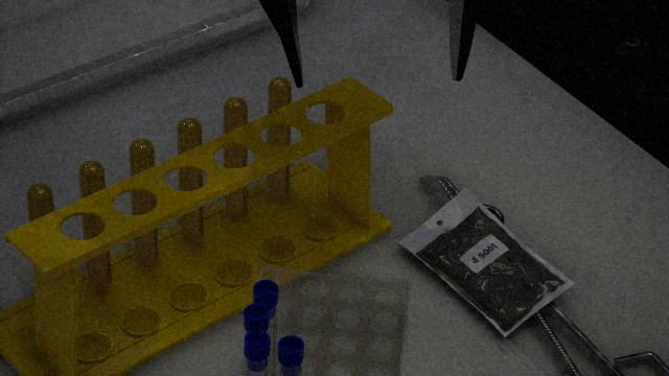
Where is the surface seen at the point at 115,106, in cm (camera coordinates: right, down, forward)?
(-14.3, -5.4, 102.5)

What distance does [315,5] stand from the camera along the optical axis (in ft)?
3.702

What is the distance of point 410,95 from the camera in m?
1.045

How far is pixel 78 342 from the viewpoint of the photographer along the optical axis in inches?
33.33

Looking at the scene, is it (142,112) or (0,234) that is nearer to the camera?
(0,234)

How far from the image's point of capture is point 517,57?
1085mm

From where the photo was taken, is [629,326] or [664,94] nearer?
[629,326]

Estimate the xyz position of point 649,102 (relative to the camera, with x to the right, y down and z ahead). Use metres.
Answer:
(0.208, -0.056, 1.037)

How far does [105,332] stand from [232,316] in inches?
2.81

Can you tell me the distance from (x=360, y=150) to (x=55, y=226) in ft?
0.625

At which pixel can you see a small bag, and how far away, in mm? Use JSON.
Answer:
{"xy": [488, 272], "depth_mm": 884}

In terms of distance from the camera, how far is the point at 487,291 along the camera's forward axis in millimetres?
877

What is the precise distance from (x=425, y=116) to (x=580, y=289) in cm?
18.4

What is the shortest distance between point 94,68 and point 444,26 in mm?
249

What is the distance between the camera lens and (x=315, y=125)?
86.1 cm

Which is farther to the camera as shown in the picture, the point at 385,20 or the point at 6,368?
the point at 385,20

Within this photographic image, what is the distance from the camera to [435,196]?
37.90 inches

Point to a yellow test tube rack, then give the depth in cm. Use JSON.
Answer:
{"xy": [170, 267], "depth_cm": 89.6}

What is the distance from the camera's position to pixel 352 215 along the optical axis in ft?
3.061
